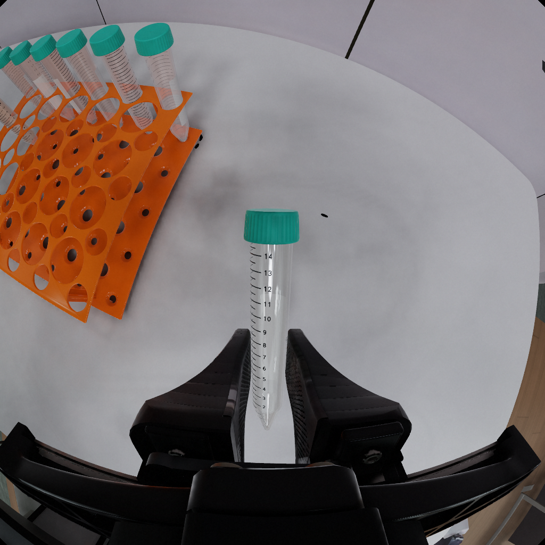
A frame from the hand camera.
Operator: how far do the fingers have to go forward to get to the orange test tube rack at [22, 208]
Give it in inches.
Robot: Looks like 1.5 in.
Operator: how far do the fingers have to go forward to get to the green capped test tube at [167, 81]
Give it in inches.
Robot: Looks like 2.0 in.
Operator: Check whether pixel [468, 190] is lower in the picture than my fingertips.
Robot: No.
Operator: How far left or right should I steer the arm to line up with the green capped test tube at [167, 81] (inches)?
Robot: Approximately 2.4 in left.
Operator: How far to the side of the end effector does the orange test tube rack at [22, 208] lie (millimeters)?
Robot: My estimate is 183 mm left.
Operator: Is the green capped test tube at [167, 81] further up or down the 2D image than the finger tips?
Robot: In the 2D image, the green capped test tube at [167, 81] appears further up.
